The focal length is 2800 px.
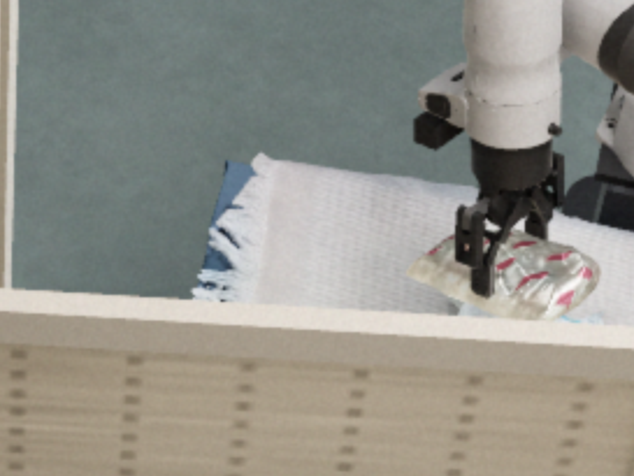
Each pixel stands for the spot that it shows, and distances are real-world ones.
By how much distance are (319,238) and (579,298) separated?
0.404 meters

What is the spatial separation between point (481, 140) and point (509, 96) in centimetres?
5.7

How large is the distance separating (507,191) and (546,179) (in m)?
0.085

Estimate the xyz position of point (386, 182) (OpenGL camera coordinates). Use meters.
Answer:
(0.074, 0.059, -2.967)

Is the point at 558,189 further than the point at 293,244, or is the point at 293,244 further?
the point at 293,244

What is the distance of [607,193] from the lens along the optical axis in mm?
2997

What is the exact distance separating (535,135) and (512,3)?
138 mm

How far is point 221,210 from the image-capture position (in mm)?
2928

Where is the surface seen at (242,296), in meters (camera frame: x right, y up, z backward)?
(-0.075, -0.059, -2.849)

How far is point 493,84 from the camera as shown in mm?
2480

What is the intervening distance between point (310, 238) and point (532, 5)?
553 millimetres

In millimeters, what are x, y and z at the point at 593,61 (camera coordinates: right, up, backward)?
(246, 157, -2486)

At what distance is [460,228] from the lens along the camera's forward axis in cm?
254.9

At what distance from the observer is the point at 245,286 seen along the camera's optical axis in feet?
9.371

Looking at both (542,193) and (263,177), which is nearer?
(542,193)

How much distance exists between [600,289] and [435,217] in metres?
0.190

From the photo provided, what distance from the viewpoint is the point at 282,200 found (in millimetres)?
2938

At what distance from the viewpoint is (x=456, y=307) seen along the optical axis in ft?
9.413

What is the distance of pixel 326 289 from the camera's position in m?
2.869

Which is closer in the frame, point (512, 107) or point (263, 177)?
point (512, 107)

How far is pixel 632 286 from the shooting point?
2908 mm
